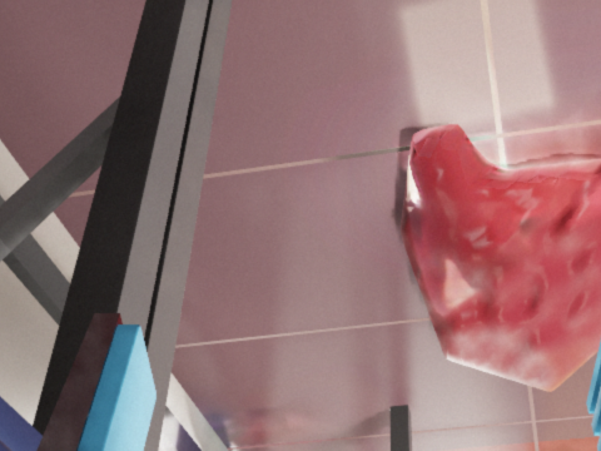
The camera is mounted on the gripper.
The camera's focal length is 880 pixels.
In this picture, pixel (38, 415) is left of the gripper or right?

left

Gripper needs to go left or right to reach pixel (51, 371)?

left

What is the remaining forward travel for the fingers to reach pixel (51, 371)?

26.2 cm

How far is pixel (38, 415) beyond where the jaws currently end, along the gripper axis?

23.5 cm

